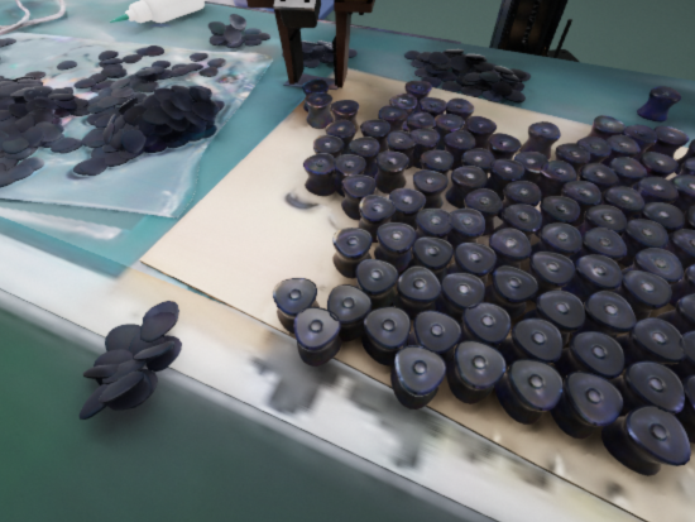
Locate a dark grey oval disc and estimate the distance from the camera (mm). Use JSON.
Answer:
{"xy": [99, 115], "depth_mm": 335}

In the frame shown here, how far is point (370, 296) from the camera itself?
0.204 m

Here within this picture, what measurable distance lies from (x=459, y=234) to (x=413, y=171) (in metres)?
0.084

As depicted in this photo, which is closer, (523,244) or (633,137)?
(523,244)

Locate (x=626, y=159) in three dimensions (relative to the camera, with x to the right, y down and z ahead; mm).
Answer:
(193, -70, 266)

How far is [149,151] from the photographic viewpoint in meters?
0.304

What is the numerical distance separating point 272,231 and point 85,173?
0.526ft

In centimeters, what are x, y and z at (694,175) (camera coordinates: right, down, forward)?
(23.4, -5.8, 26.0)

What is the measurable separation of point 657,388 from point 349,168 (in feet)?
0.655

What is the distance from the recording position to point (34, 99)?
325 millimetres

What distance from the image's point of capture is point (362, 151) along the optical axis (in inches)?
10.72

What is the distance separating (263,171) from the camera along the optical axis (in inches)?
11.43

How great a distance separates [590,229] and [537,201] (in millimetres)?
33

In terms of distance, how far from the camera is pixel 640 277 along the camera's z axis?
206 millimetres

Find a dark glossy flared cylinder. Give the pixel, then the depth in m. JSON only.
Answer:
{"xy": [356, 166], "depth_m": 0.262}

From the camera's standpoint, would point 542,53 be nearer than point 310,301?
No

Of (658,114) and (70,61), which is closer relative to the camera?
(658,114)

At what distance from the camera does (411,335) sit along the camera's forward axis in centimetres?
20.3

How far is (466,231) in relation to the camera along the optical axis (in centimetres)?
22.5
